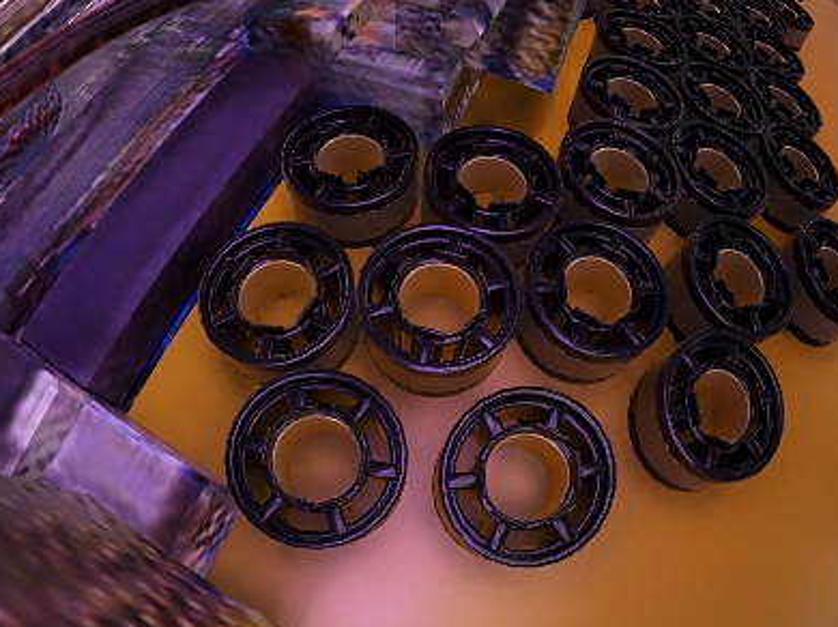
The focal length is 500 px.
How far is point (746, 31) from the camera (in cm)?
11.2
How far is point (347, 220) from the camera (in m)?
0.09
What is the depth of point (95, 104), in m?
0.12
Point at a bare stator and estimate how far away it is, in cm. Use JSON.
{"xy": [323, 151], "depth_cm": 9.4}
